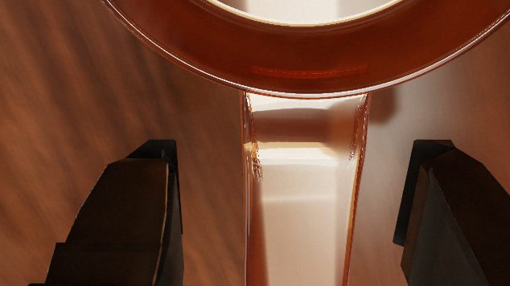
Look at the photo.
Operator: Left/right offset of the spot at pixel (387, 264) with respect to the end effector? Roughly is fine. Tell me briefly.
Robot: Something like 3 centimetres right.
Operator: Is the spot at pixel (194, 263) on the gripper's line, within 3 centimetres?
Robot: No.
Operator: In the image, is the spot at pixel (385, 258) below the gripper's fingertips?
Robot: Yes.
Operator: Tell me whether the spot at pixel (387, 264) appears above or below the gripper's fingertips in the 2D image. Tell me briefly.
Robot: The spot at pixel (387, 264) appears below the gripper's fingertips in the 2D image.
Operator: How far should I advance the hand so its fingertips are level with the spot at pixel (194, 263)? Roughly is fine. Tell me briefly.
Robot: About 2 centimetres along the axis.
